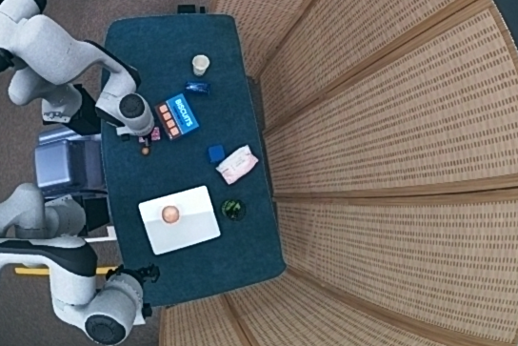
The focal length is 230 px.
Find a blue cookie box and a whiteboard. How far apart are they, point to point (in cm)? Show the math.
Blue cookie box: at (173, 127), depth ~ 90.3 cm
Whiteboard: at (169, 235), depth ~ 87.3 cm
Gap across the image ~ 44.7 cm
Depth gap = 90.3 - 87.3 = 3.0 cm
Straight-line distance = sqrt(gap across the image**2 + depth gap**2) = sqrt(44.7**2 + 3.0**2) = 44.8 cm
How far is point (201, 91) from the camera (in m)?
1.00
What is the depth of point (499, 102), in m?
0.36
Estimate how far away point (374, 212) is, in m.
0.85
